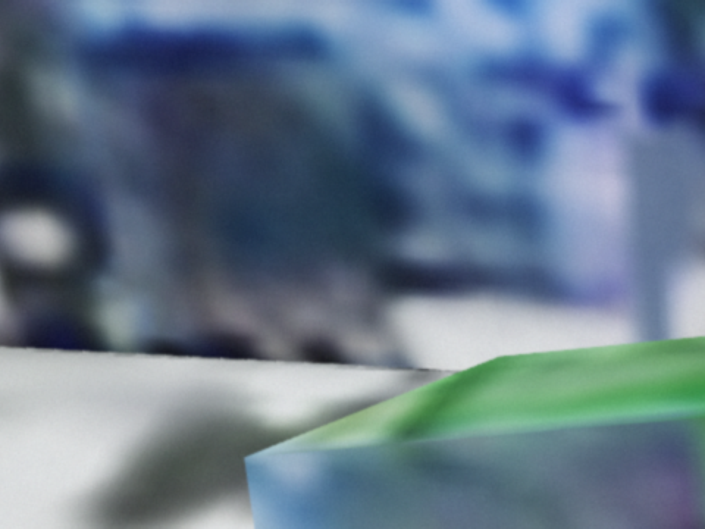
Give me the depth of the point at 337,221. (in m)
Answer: I'd estimate 0.447 m.
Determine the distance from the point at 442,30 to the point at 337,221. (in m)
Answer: Best guess: 0.037 m.
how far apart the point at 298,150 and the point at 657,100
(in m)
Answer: My estimate is 0.055 m.
